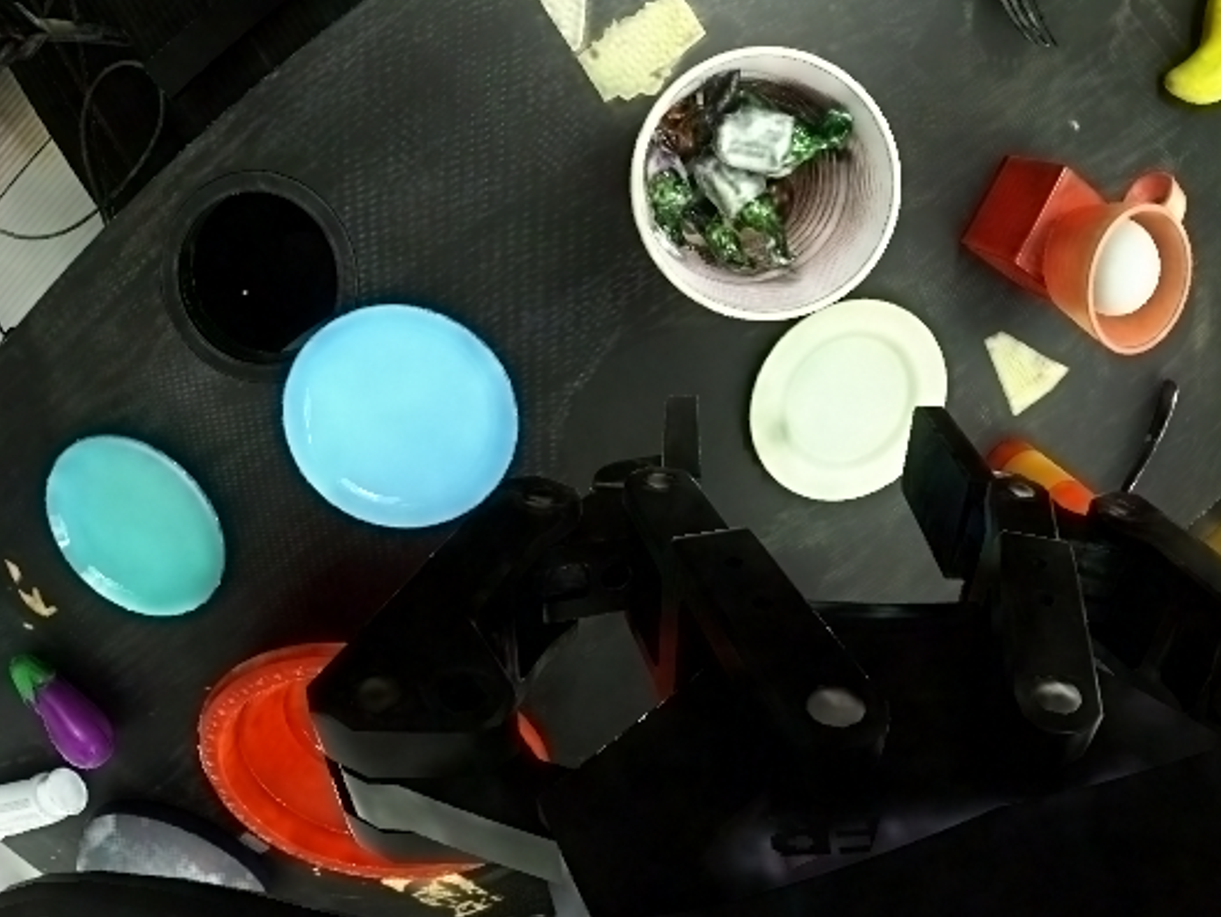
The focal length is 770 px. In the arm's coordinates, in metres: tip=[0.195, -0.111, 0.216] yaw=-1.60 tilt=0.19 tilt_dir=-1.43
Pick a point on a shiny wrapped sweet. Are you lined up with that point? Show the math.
Shiny wrapped sweet: pixel (762, 145)
Spot straight below the gripper: (674, 282)
Gap right in the picture ≈ 0.009 m
Gap up in the picture ≈ 0.060 m
Picture right, in the arm's axes = (cos(yaw), sin(yaw)) = (cos(-1.60), sin(-1.60)) = (-0.029, -1.000)
Picture up, in the arm's axes = (-sin(yaw), cos(yaw)) = (1.000, -0.029)
Move = gap right × picture right + gap up × picture up = 0.009 × (-0.029, -1.000) + 0.060 × (1.000, -0.029) = (0.060, -0.011) m
Goal = tip + move = (0.195, -0.111) + (0.060, -0.011) = (0.255, -0.122) m
Length of the move = √(0.060² + (-0.011)²) = 0.061 m
Lined up (within 0.02 m)? 0.061 ≥ 0.02, so no
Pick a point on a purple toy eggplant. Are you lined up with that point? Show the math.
Purple toy eggplant: pixel (61, 716)
Spot straight below the gripper: (674, 282)
Gap right in the picture ≈ -0.336 m
Gap up in the picture ≈ -0.220 m
Picture right, in the arm's axes = (cos(yaw), sin(yaw)) = (cos(-1.60), sin(-1.60)) = (-0.029, -1.000)
Picture up, in the arm's axes = (-sin(yaw), cos(yaw)) = (1.000, -0.029)
Move = gap right × picture right + gap up × picture up = -0.336 × (-0.029, -1.000) + (-0.220) × (1.000, -0.029) = (-0.210, 0.342) m
Goal = tip + move = (0.195, -0.111) + (-0.210, 0.342) = (-0.015, 0.231) m
Length of the move = √((-0.210)² + 0.342²) = 0.401 m
Lined up (within 0.02 m)? 0.401 ≥ 0.02, so no
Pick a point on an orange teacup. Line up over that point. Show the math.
Orange teacup: pixel (1073, 265)
Spot straight below the gripper: (674, 282)
Gap right in the picture ≈ 0.136 m
Gap up in the picture ≈ 0.027 m
Picture right, in the arm's axes = (cos(yaw), sin(yaw)) = (cos(-1.60), sin(-1.60)) = (-0.029, -1.000)
Picture up, in the arm's axes = (-sin(yaw), cos(yaw)) = (1.000, -0.029)
Move = gap right × picture right + gap up × picture up = 0.136 × (-0.029, -1.000) + 0.027 × (1.000, -0.029) = (0.023, -0.137) m
Goal = tip + move = (0.195, -0.111) + (0.023, -0.137) = (0.218, -0.248) m
Length of the move = √(0.023² + (-0.137)²) = 0.139 m
Already lined up (within 0.02 m)? 0.139 ≥ 0.02, so no
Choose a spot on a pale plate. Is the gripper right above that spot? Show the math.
Pale plate: pixel (813, 379)
Spot straight below the gripper: (674, 282)
Gap right in the picture ≈ 0.064 m
Gap up in the picture ≈ -0.042 m
Picture right, in the arm's axes = (cos(yaw), sin(yaw)) = (cos(-1.60), sin(-1.60)) = (-0.029, -1.000)
Picture up, in the arm's axes = (-sin(yaw), cos(yaw)) = (1.000, -0.029)
Move = gap right × picture right + gap up × picture up = 0.064 × (-0.029, -1.000) + (-0.042) × (1.000, -0.029) = (-0.044, -0.063) m
Goal = tip + move = (0.195, -0.111) + (-0.044, -0.063) = (0.151, -0.174) m
Length of the move = √((-0.044)² + (-0.063)²) = 0.077 m
Lined up (within 0.02 m)? 0.077 ≥ 0.02, so no
